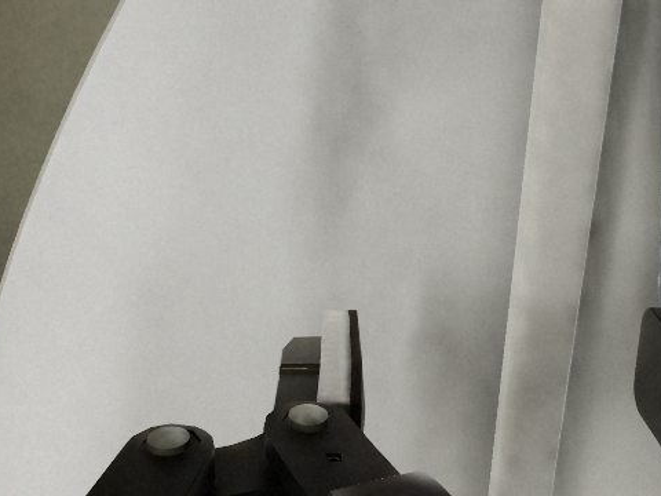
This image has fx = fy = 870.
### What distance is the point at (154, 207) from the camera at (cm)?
~20.6cm

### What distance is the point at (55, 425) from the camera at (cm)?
~23.0cm

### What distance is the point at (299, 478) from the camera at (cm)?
~10.7cm

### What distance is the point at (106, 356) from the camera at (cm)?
~22.1cm

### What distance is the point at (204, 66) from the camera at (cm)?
~19.3cm

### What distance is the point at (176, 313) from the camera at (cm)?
~21.5cm

